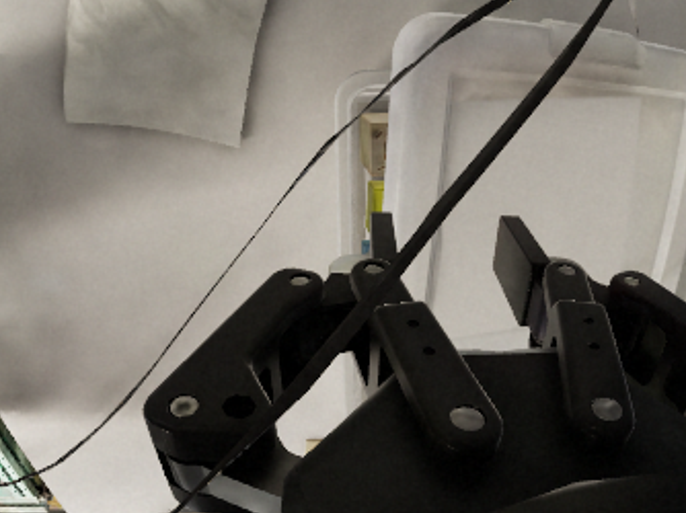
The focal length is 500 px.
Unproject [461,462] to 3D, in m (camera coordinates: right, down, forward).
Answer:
(0.018, 0.032, 0.072)

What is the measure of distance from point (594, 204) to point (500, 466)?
21.8 centimetres

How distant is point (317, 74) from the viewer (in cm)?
31.5

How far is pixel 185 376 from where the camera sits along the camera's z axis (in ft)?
0.292

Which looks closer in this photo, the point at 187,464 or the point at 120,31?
the point at 187,464

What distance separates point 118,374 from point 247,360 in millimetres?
353

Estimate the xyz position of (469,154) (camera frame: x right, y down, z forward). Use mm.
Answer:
(59, -48, 227)

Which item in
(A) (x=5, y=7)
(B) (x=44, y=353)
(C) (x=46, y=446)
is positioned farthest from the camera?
(C) (x=46, y=446)

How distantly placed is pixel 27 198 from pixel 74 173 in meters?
0.046

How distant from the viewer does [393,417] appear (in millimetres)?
85

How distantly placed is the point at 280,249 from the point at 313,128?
9.2 centimetres

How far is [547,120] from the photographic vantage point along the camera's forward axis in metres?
0.223

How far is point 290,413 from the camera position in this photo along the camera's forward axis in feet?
1.411

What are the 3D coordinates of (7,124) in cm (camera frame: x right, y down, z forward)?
(-24.2, -9.1, 29.4)

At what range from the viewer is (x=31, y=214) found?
0.324 meters

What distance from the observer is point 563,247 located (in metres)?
0.259

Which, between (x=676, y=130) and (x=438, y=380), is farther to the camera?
(x=676, y=130)

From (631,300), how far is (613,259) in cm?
17.7

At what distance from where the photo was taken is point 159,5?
0.276 m

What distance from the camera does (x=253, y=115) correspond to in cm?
32.0

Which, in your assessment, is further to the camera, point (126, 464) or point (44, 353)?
point (126, 464)

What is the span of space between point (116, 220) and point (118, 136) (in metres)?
0.062

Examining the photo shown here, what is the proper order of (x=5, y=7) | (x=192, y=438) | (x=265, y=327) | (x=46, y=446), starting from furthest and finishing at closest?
(x=46, y=446), (x=5, y=7), (x=265, y=327), (x=192, y=438)
